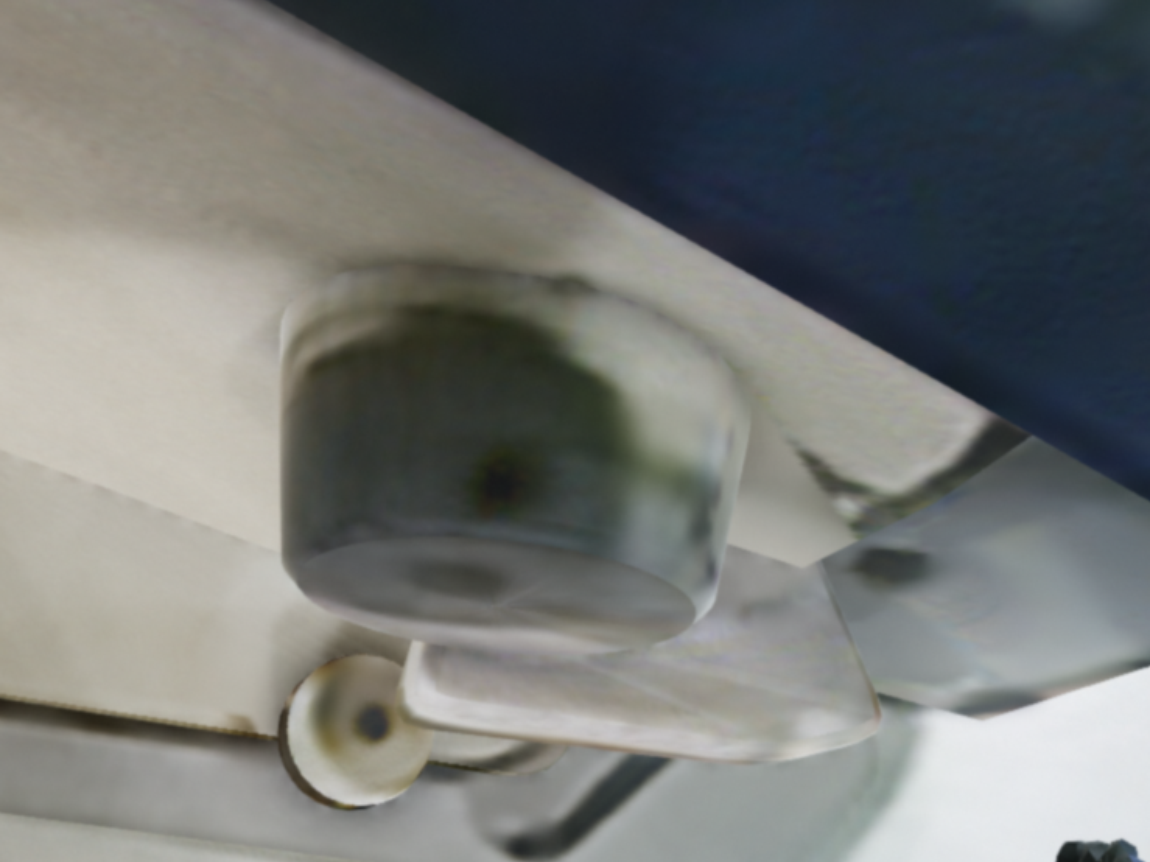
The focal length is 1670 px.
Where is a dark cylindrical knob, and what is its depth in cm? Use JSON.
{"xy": [486, 466], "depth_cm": 16.4}
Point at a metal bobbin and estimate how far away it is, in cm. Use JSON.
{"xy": [347, 767], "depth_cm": 26.1}
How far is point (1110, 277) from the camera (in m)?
0.147
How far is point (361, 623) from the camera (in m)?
0.197
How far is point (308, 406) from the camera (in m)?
0.177
